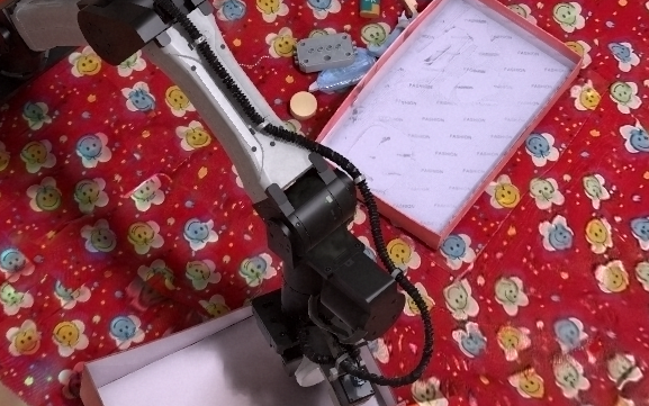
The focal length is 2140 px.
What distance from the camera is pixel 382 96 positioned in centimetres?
238.4

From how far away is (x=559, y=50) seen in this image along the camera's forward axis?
2.404 meters

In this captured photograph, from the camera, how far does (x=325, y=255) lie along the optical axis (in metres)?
2.001

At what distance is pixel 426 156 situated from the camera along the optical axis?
2351 mm

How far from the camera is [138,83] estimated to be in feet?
7.742

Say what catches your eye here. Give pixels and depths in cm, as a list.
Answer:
- grey plastic block [314, 53]: 238.5 cm

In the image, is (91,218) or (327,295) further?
(91,218)

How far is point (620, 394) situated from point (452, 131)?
1.118 ft

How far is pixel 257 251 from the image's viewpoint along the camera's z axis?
229.2 cm

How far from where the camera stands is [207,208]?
231.2 cm

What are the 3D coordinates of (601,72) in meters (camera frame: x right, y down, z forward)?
(0.312, -0.147, 2.428)

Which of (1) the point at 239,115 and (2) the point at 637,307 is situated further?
(2) the point at 637,307

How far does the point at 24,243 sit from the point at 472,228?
1.583 ft

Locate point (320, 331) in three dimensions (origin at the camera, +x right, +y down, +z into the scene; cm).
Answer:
(-0.4, 12.5, 209.2)

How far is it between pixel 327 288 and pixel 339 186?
0.334ft

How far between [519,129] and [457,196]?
0.112 metres

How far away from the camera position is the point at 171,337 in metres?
2.166
